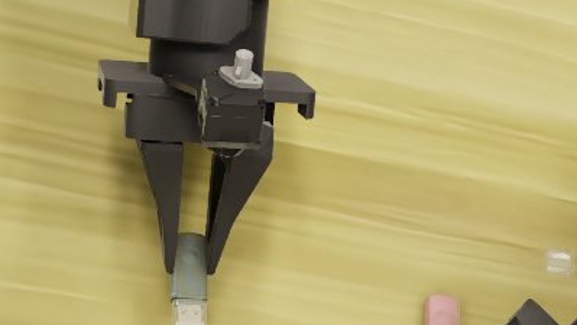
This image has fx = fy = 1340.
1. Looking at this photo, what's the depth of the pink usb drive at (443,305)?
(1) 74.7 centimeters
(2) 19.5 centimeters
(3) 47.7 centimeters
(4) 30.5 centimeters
1
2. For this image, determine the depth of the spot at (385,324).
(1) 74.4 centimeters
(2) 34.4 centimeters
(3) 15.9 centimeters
1
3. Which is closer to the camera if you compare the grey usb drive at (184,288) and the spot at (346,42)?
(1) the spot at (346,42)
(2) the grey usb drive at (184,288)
2
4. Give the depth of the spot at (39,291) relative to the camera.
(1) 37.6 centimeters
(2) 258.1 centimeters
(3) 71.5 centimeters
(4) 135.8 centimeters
3
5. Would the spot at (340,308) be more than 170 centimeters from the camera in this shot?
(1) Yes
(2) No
2
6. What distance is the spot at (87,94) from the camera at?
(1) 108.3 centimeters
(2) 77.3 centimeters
2
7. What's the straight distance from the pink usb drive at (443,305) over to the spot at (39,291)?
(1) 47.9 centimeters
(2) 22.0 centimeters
2
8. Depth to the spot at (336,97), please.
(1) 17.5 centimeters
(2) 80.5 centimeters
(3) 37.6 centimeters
2
